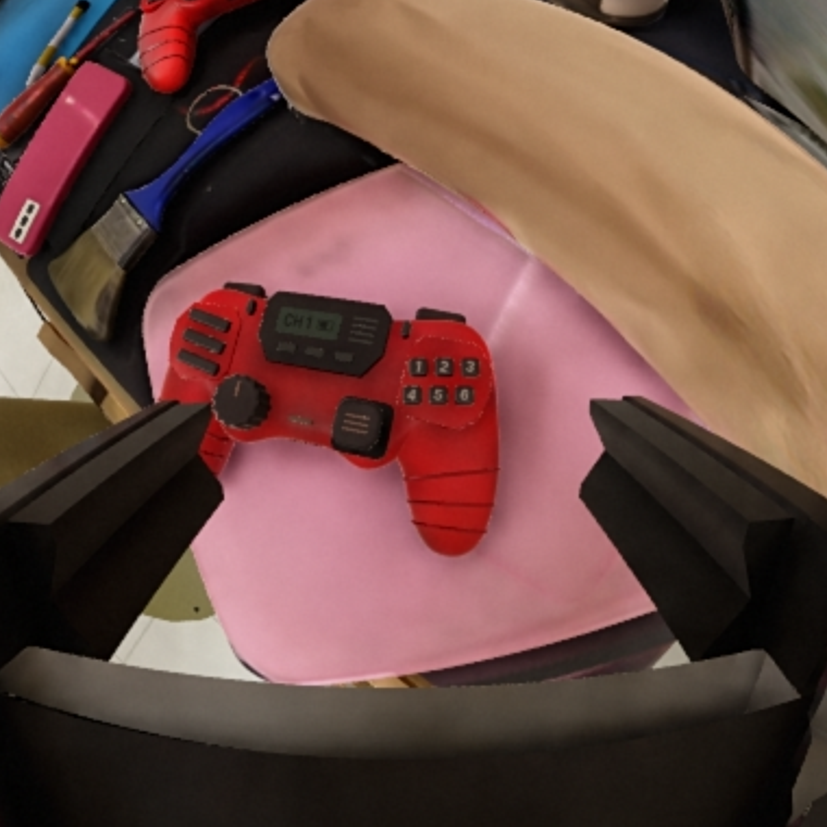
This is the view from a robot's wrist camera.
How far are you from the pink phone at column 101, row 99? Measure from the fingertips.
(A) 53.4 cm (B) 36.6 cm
(B)
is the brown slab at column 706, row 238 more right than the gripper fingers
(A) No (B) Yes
(B)
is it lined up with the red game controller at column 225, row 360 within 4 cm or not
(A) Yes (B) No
(B)
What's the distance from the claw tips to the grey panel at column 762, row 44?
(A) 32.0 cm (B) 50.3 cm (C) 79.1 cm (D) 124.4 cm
(A)
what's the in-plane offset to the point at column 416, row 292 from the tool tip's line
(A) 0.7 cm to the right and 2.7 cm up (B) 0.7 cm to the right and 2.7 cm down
(A)
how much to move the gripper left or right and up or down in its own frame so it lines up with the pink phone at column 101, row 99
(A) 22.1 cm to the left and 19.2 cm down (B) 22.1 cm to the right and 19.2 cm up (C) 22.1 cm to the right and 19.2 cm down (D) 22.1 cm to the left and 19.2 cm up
(D)
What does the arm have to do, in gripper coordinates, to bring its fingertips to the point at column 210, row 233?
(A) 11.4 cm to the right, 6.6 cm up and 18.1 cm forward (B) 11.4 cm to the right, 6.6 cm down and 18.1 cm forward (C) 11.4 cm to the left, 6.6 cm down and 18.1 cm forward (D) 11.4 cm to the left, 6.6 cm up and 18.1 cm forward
(D)
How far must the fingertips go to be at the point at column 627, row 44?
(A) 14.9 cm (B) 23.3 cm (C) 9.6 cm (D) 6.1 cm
(B)
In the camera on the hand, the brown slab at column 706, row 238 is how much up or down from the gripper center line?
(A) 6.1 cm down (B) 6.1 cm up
(B)
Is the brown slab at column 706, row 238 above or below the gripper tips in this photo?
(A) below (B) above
(B)
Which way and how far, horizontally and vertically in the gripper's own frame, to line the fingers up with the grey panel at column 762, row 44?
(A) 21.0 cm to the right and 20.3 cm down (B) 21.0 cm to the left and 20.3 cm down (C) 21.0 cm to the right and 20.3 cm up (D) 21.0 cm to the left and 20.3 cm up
(C)
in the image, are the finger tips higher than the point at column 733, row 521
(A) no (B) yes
(B)
